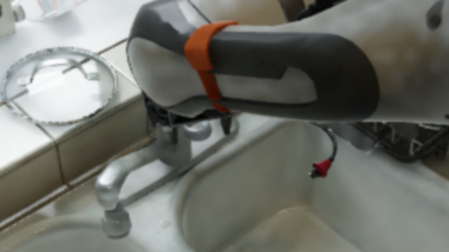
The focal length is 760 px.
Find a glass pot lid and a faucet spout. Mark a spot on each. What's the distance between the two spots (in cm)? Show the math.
Glass pot lid: at (56, 94), depth ≈ 107.9 cm
Faucet spout: at (112, 184), depth ≈ 84.4 cm
Difference across the image ≈ 15.5 cm
Depth difference = 107.9 - 84.4 = 23.5 cm
Total distance = sqrt(difference across the image^2 + depth difference^2) = sqrt(15.5^2 + 23.5^2) = 28.2 cm
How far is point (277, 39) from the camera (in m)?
0.494
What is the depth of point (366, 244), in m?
1.233
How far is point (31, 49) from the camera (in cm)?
118.2
